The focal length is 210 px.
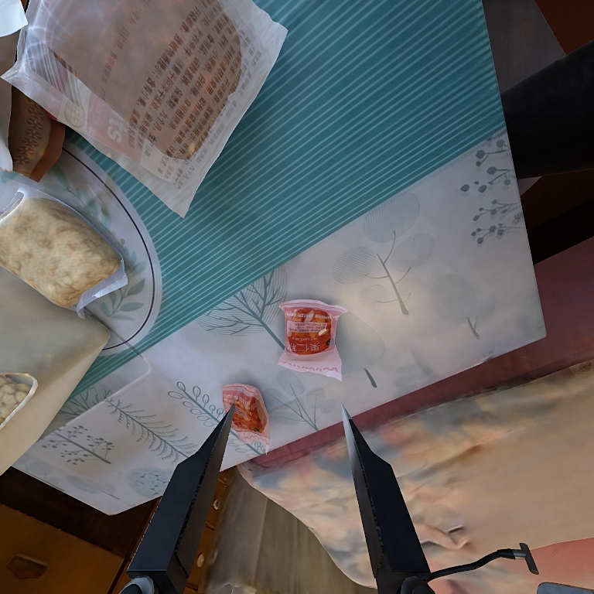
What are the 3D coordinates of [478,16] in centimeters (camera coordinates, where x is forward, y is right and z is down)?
(12.0, 10.6, -16.4)

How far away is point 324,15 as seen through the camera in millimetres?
120

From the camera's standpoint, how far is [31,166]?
0.134m

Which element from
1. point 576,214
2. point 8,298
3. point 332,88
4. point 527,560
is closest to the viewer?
point 332,88

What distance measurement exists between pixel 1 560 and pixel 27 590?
9.9 cm

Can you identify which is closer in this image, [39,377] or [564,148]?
[39,377]

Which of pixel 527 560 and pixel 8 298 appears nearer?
pixel 8 298

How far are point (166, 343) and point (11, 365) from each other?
0.093 metres

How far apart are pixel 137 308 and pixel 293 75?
22.2 cm

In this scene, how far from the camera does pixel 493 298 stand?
190mm

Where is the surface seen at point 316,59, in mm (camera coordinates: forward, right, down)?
(127, 12, -147)

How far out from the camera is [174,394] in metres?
0.237

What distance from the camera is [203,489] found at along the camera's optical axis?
0.077 m

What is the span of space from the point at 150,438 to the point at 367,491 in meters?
0.311

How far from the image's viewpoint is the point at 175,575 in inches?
2.38

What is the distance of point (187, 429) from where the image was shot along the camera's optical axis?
0.260 metres

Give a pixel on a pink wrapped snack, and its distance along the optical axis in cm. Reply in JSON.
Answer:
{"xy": [310, 356], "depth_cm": 19.0}

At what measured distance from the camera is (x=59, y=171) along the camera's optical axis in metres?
0.150
